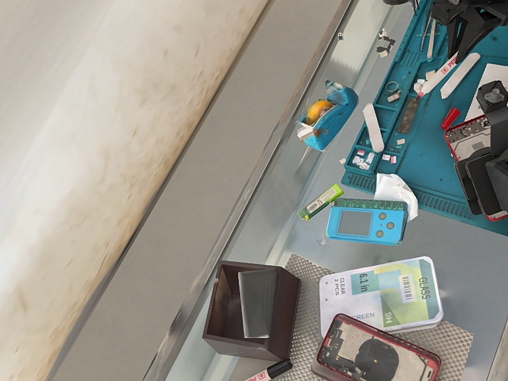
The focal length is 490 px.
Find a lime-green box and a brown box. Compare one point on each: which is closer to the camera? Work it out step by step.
Lime-green box: pixel (304, 215), depth ≈ 78.6 cm
Brown box: pixel (250, 320), depth ≈ 60.1 cm
Compare the depths: 60.1 < 78.6
Answer: brown box
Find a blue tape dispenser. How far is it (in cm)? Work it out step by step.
Position in the image: (323, 126)
Edge pixels: (305, 144), (344, 86)
Size in pixels = sqrt((344 - 305)^2 + (144 - 86)^2) = 70 px
True size ≈ 11.7 cm
Distance from the camera = focal length * true size / size in pixels = 490 * 11.7 / 70 = 81.9 cm
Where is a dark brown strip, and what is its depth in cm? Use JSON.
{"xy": [408, 111], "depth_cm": 80.6}
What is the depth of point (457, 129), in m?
0.68
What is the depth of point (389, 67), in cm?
85.2
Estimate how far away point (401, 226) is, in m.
0.72
